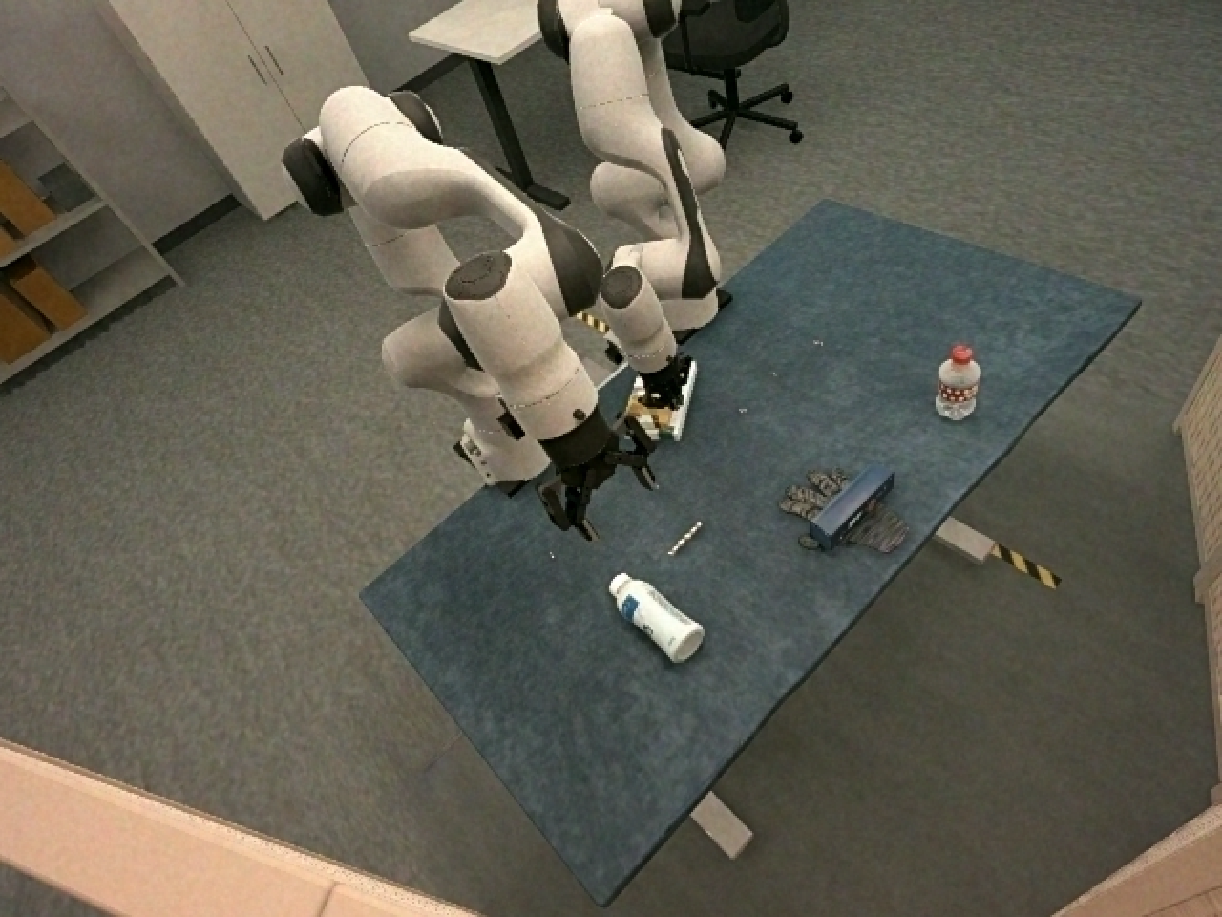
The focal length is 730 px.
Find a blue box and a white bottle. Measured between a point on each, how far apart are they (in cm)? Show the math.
Blue box: at (846, 516), depth ≈ 116.8 cm
White bottle: at (688, 639), depth ≈ 111.1 cm
Offset in the image plane ≈ 31.8 cm
Depth offset = 116.8 − 111.1 = 5.7 cm
Total distance = √(offset in the image plane² + depth offset²) = √(31.8² + 5.7²) = 32.3 cm
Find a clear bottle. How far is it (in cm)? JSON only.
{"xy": [949, 402], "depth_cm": 125.6}
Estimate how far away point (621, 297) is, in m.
1.09
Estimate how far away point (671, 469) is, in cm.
138.6
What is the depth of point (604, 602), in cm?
124.6
